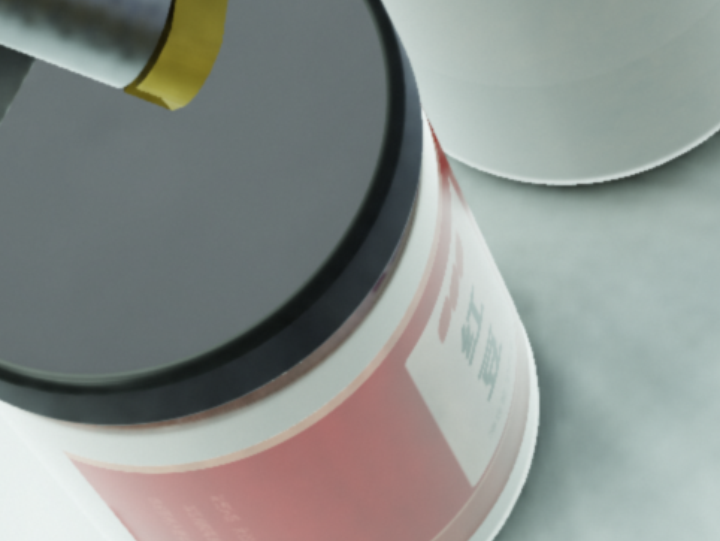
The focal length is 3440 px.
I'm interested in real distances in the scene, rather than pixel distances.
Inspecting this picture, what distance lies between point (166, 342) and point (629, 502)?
0.431ft

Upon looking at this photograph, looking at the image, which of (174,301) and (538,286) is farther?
(538,286)

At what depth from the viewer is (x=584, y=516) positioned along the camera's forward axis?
59.9 centimetres

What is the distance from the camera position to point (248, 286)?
0.495 metres

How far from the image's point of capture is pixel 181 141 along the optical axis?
1.667 ft

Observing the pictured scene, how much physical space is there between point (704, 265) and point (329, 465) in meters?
0.107

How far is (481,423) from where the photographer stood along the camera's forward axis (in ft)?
1.865

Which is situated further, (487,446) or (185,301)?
(487,446)

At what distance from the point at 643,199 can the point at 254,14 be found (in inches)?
5.10

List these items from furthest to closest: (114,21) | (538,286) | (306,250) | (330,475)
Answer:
(538,286) > (330,475) > (306,250) > (114,21)

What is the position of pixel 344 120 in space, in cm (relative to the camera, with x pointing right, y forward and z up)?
(-0.2, 50.3, 2.2)

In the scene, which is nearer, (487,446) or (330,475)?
(330,475)

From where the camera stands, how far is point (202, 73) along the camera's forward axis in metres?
0.246

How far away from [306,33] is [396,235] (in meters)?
0.033

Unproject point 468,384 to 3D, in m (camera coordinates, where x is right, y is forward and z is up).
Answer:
(0.018, 0.557, -0.019)

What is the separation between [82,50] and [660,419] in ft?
1.212

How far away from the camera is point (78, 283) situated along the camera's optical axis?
50.2 centimetres

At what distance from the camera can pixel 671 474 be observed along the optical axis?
598 mm

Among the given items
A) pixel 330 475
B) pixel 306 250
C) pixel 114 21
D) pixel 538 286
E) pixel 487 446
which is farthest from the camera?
pixel 538 286

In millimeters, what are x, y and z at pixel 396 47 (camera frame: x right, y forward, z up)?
(5, 507, 33)

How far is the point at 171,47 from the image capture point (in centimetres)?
24.5

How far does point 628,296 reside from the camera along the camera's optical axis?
615mm
